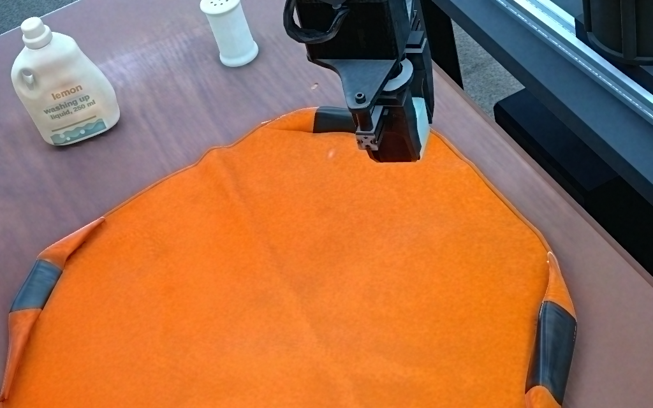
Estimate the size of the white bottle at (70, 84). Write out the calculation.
Physical size ~ 5.6 cm
Opposite edges: (27, 111), (98, 68)
Apparent size = sqrt((98 - 27)**2 + (111 - 68)**2) = 83 px
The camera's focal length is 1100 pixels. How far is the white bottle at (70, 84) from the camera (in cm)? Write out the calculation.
Depth = focal length * physical size / apparent size = 1100 * 5.6 / 83 = 74.2 cm
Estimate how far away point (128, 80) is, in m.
0.81
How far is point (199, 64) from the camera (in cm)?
80.2
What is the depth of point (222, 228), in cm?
67.2
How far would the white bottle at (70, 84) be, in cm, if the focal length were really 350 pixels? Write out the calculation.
Depth = focal length * physical size / apparent size = 350 * 5.6 / 83 = 23.6 cm
